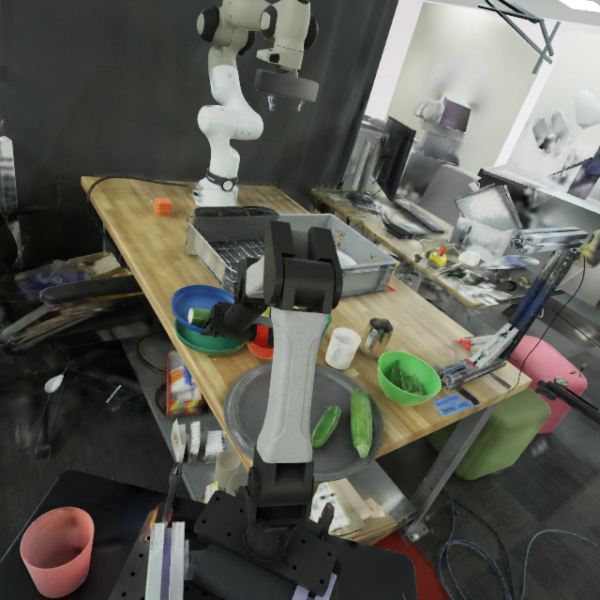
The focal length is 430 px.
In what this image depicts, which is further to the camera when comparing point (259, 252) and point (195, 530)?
point (259, 252)

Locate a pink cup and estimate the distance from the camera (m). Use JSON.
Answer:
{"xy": [61, 574], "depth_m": 0.523}

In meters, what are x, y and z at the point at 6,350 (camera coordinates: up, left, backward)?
(-0.150, 0.881, -1.302)

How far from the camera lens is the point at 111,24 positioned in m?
1.541

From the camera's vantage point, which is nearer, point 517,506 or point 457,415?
point 457,415

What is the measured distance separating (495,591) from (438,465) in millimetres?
528

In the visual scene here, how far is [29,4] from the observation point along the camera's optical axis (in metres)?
1.396

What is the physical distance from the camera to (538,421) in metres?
1.817

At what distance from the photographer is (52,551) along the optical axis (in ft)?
1.935

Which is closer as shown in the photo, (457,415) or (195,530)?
(195,530)

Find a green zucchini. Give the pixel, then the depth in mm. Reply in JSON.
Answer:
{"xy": [361, 417], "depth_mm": 912}

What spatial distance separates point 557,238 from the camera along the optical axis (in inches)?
38.25

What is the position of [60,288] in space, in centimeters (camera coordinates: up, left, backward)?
(3.4, 70.0, -127.0)

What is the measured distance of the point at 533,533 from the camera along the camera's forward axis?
174.8 centimetres

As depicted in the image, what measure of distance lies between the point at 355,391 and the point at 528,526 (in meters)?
1.332

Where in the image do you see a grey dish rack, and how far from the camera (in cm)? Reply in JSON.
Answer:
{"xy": [211, 255], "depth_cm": 123.3}

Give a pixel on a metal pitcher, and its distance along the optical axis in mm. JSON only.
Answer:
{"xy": [371, 344], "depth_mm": 1159}

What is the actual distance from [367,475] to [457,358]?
1.997 ft

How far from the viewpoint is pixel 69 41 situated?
1.505 m

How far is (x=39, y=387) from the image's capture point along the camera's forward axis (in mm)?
1754

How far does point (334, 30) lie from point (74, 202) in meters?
1.404

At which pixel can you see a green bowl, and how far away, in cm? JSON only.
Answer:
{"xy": [421, 372], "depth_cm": 110.1}
